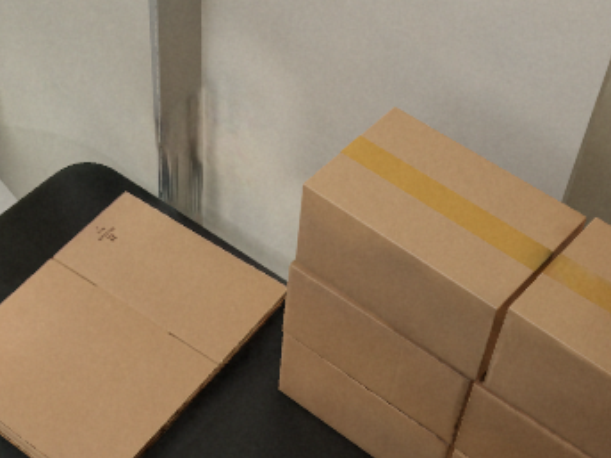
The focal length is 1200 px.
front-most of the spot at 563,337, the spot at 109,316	The spot at 563,337.
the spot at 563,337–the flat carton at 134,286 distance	1.00 m.
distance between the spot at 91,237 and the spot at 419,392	0.85 m.
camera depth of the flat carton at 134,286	2.45 m.
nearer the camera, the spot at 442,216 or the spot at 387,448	The spot at 442,216.
